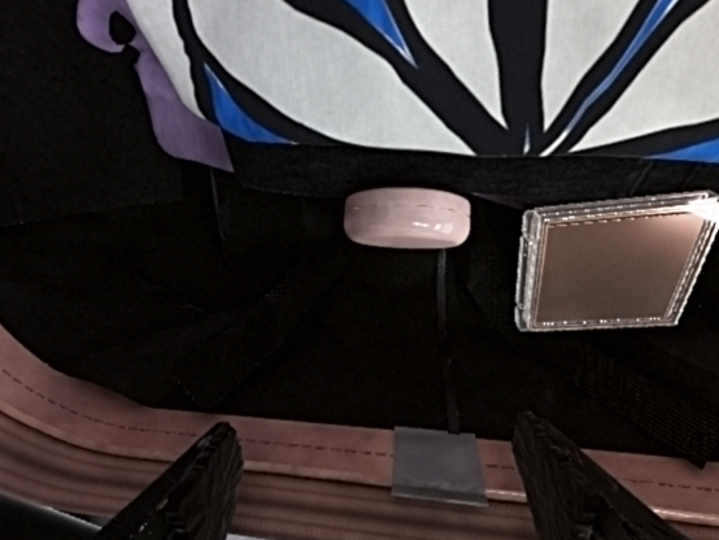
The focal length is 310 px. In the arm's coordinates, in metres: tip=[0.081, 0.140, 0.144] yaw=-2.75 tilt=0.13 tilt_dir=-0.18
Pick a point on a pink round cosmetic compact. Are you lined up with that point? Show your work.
Pink round cosmetic compact: at (365, 225)
Spot straight below the gripper: (395, 274)
Gap right in the picture ≈ -0.010 m
Gap up in the picture ≈ 0.046 m
Picture right, in the arm's axes = (cos(yaw), sin(yaw)) = (cos(-2.75), sin(-2.75)) = (-0.924, -0.382)
Picture up, in the arm's axes = (-sin(yaw), cos(yaw)) = (0.382, -0.924)
Move = gap right · picture right + gap up · picture up = -0.010 · (-0.924, -0.382) + 0.046 · (0.382, -0.924) = (0.027, -0.039) m
Goal = tip + move = (0.081, 0.140) + (0.027, -0.039) = (0.108, 0.101) m
Length of the move = √(0.027² + (-0.039)²) = 0.047 m
Lined up (within 0.02 m)? 0.047 ≥ 0.02, so no
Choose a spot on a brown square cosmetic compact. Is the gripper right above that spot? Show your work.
Brown square cosmetic compact: at (601, 268)
Spot straight below the gripper: (395, 274)
Gap right in the picture ≈ 0.088 m
Gap up in the picture ≈ 0.025 m
Picture right, in the arm's axes = (cos(yaw), sin(yaw)) = (cos(-2.75), sin(-2.75)) = (-0.924, -0.382)
Picture up, in the arm's axes = (-sin(yaw), cos(yaw)) = (0.382, -0.924)
Move = gap right · picture right + gap up · picture up = 0.088 · (-0.924, -0.382) + 0.025 · (0.382, -0.924) = (-0.072, -0.057) m
Goal = tip + move = (0.081, 0.140) + (-0.072, -0.057) = (0.009, 0.083) m
Length of the move = √((-0.072)² + (-0.057)²) = 0.092 m
Lined up (within 0.02 m)? 0.092 ≥ 0.02, so no
